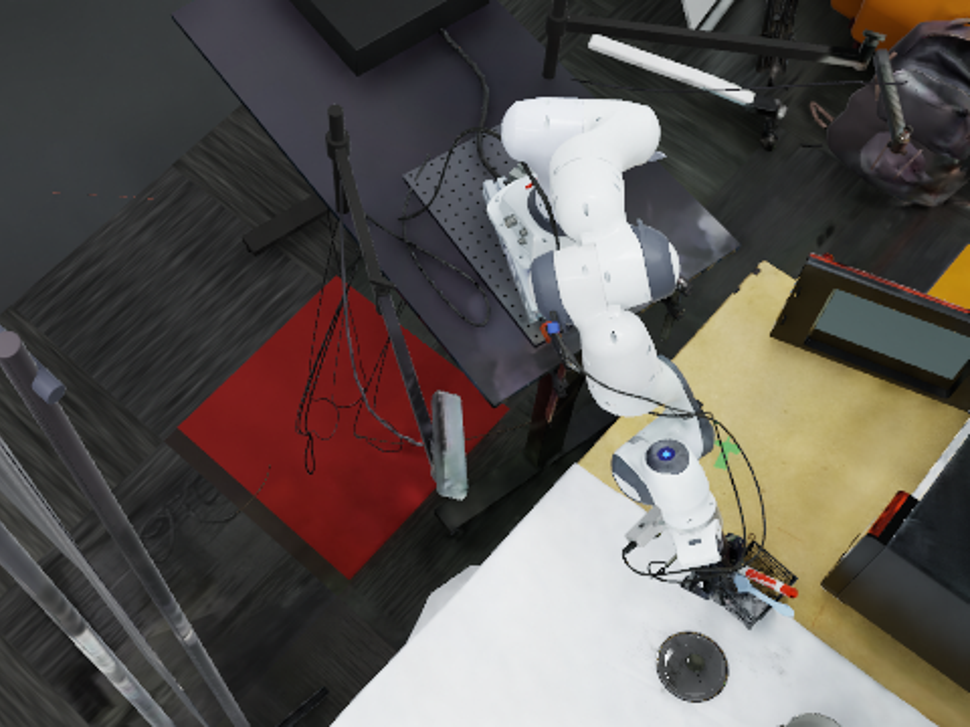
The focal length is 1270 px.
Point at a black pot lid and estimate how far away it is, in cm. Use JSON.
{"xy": [675, 659], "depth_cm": 218.1}
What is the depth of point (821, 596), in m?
2.24
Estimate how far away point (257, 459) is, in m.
3.21
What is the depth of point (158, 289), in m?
3.46
